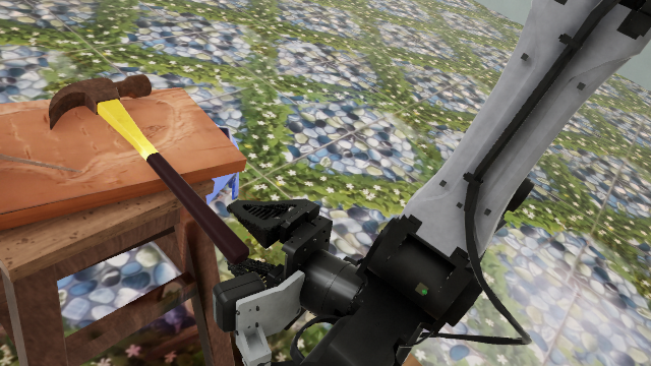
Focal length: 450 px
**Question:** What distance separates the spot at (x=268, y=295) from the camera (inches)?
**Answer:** 14.4 in

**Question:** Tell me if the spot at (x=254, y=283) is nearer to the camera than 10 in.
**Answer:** nope

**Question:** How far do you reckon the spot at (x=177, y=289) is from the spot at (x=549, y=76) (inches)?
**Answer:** 19.8 in

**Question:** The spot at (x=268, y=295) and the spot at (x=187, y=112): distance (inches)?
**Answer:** 13.0 in

